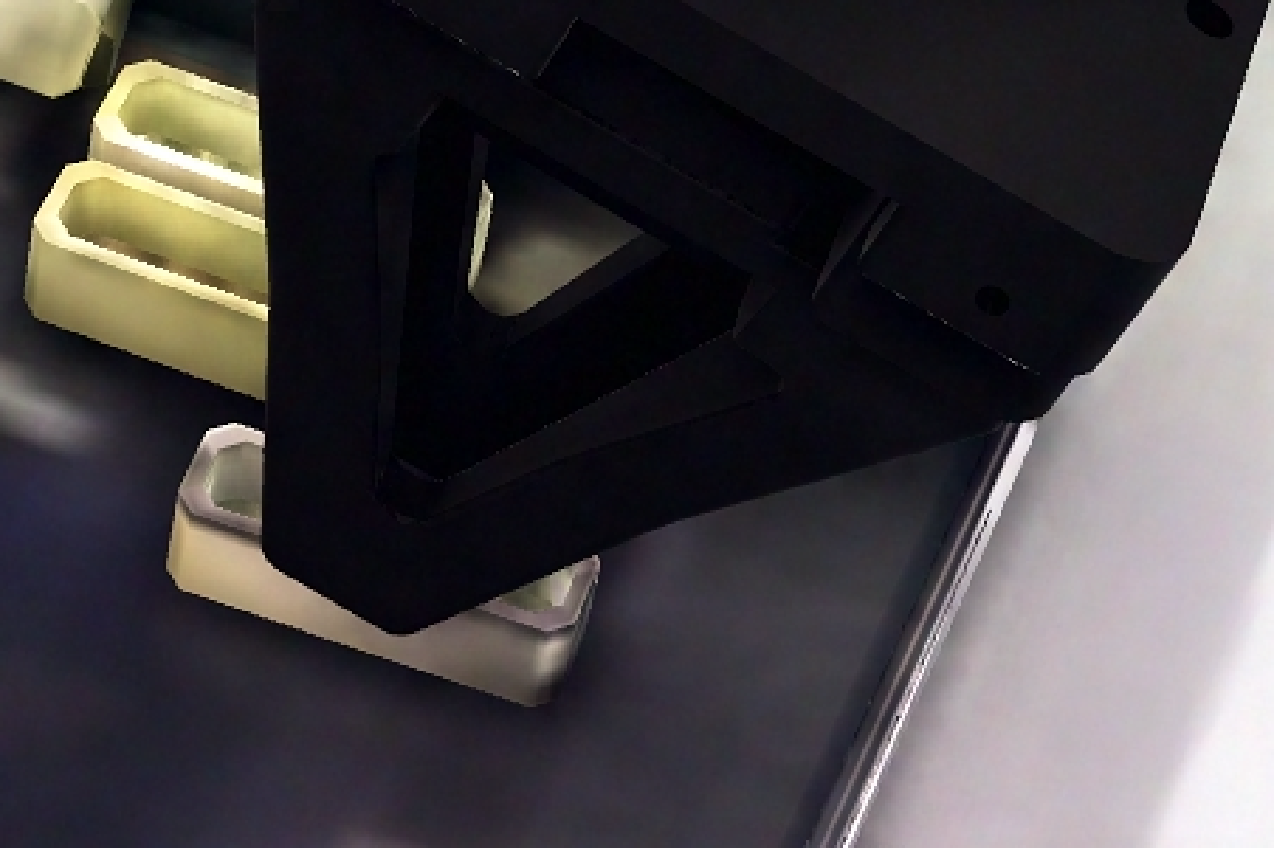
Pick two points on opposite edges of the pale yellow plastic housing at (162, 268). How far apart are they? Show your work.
True size ≈ 1.5 cm
Edges: (132, 354), (190, 194)
Size in the image = √((190 - 132)² + (354 - 194)²) = 170 px
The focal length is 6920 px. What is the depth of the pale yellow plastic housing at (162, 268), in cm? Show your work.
Distance = focal length × true size / size in the image = 6920 × 1.5 / 170 = 61.1 cm
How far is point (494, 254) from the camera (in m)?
0.624
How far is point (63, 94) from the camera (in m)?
0.621
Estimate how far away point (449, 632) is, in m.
0.584
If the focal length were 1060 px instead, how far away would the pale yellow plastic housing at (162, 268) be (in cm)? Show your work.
Distance = focal length × true size / size in the image = 1060 × 1.5 / 170 = 9.4 cm
